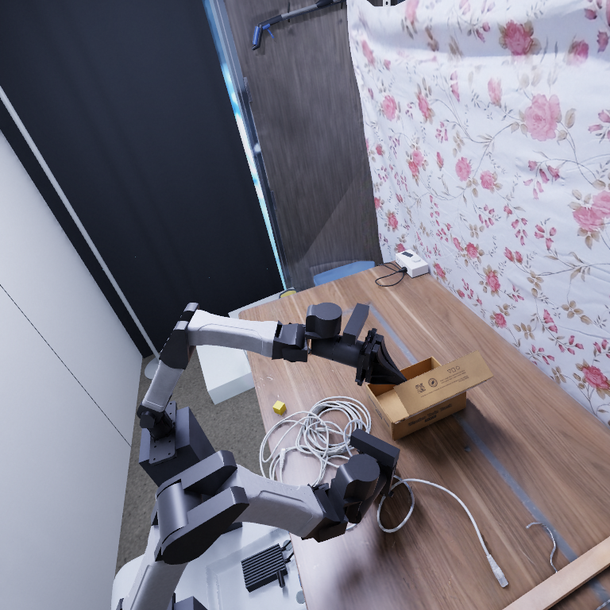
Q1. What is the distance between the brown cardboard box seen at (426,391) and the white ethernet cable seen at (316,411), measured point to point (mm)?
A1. 351 mm.

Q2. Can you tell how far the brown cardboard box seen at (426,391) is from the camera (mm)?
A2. 768 mm.

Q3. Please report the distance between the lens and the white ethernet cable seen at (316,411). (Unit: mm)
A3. 1023 mm.

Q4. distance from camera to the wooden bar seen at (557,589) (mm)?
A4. 628 mm.

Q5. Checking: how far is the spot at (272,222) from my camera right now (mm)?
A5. 2541 mm.

